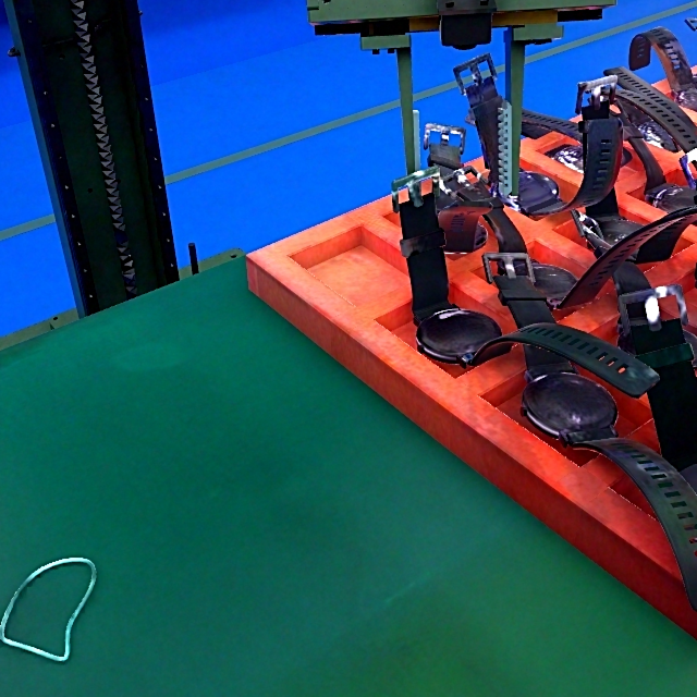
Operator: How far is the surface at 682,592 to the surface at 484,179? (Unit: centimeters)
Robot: About 28.7 cm.
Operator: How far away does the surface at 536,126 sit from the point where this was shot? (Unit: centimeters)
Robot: About 67.5 cm.
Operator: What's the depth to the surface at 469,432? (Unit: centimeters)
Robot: About 43.5 cm.
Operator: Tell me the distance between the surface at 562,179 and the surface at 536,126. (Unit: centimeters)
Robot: About 7.4 cm.
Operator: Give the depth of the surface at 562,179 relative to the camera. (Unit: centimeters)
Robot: About 61.8 cm.
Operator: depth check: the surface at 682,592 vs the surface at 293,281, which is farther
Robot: The surface at 293,281.
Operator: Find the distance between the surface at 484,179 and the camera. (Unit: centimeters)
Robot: About 56.9 cm.
